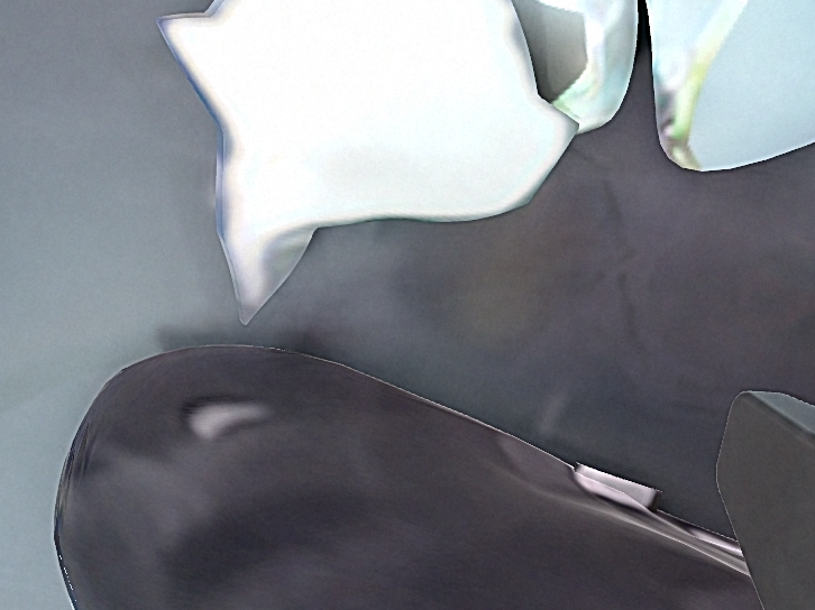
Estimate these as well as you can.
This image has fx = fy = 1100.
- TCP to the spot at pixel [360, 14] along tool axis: 9 cm
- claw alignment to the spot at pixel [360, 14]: 1 cm to the right, then 3 cm up
